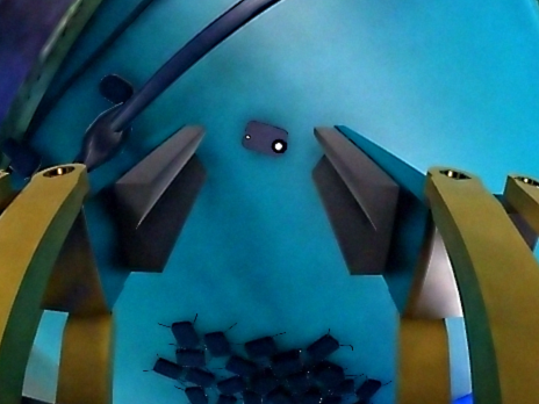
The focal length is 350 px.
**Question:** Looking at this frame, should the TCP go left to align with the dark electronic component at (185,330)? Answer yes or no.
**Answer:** Yes.

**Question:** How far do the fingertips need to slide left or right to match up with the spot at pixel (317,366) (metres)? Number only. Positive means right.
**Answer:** 0.04

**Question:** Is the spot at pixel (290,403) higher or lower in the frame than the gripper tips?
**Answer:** Lower.

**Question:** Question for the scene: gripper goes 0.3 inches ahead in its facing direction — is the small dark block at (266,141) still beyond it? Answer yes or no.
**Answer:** Yes.

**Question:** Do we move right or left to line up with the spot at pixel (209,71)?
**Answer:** left

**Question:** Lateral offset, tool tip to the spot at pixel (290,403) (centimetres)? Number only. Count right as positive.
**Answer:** 2

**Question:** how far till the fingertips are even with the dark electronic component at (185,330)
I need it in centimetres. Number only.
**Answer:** 2

